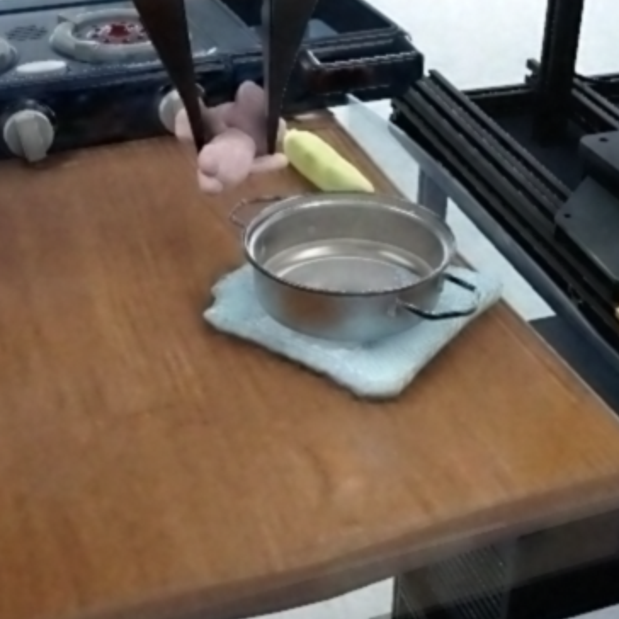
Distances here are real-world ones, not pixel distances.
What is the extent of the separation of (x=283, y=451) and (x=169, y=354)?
89 mm

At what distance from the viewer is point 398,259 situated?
611 millimetres

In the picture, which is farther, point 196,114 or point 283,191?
point 283,191

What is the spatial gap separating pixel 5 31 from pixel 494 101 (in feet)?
1.274

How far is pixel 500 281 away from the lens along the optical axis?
0.592 metres

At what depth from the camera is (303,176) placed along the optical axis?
2.355ft

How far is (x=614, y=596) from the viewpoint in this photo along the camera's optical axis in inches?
42.12

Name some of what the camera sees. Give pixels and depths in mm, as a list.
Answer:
- pink toy (230, 133): 581 mm
- stove knob (34, 138): 716 mm
- silver metal pot (312, 271): 604 mm

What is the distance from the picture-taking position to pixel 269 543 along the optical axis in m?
0.450

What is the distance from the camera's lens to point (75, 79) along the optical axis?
731 millimetres

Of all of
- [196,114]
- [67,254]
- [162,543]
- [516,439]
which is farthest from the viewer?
[67,254]

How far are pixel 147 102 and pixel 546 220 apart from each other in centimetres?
25.7

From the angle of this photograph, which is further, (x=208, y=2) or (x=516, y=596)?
(x=516, y=596)

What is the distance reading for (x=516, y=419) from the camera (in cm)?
51.6

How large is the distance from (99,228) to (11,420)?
173mm

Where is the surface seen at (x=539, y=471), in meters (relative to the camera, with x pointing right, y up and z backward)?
(0.094, -0.066, -0.486)

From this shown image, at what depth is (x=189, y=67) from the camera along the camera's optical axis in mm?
546

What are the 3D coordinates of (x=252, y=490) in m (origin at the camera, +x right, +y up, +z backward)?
(-0.023, -0.072, -0.476)
